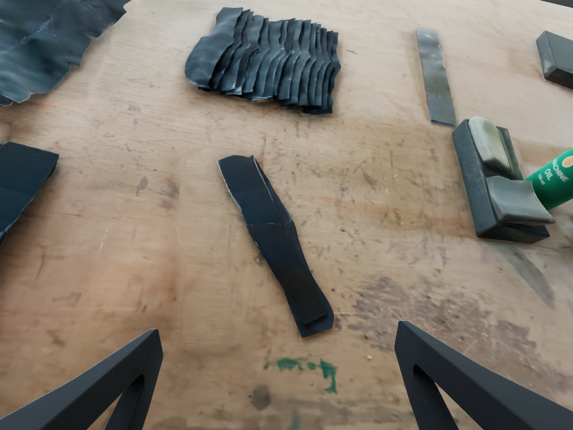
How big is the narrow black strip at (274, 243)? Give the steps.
Real size ≈ 19.8 cm
Endpoints: (232, 155), (311, 321)
Apparent size = √((311 − 232)² + (321 − 155)²) = 184 px
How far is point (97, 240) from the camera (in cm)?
26.5
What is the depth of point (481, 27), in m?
0.620
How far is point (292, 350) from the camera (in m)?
0.248
